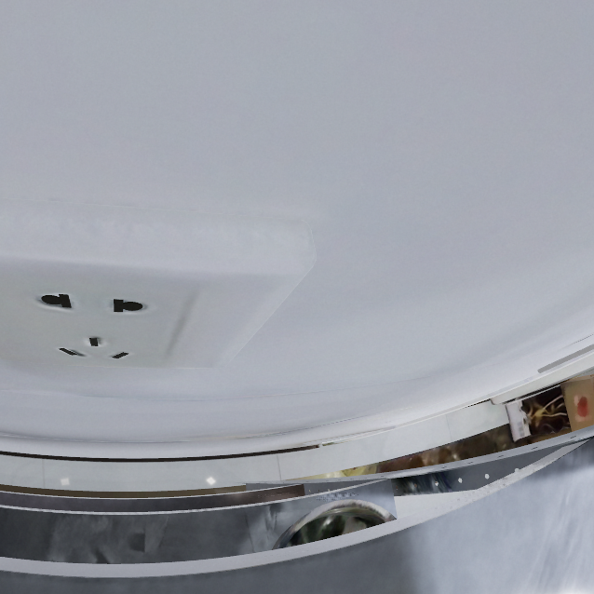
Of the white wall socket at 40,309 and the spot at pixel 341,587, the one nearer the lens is the white wall socket at 40,309.
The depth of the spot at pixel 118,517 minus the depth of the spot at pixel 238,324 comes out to 360 millimetres.
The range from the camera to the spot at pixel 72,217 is 69 millimetres.
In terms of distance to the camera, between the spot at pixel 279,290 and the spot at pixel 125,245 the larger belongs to the spot at pixel 279,290.
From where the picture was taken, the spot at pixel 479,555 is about 243 millimetres away.
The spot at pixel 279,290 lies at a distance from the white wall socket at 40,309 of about 57 millimetres.
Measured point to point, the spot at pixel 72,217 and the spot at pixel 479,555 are 314 millimetres apart.
